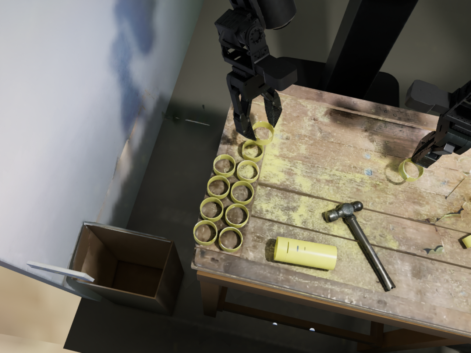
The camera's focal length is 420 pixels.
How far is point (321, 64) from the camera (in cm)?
188.9
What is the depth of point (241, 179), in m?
0.98
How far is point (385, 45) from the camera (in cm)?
133.6
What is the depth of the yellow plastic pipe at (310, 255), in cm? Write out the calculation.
True size ~ 5.1 cm
Edge pixels: (309, 266), (313, 242)
Size in the image = sqrt((313 - 309)**2 + (266 - 242)**2) = 24 px
Depth = focal length * true size / size in the image = 420 * 5.1 / 24 = 89.2 cm
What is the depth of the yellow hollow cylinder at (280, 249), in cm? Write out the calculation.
True size ~ 5.1 cm
Edge pixels: (279, 261), (283, 237)
Size in the image = sqrt((283 - 279)**2 + (261 - 237)**2) = 24 px
Depth = focal length * true size / size in the image = 420 * 5.1 / 24 = 89.2 cm
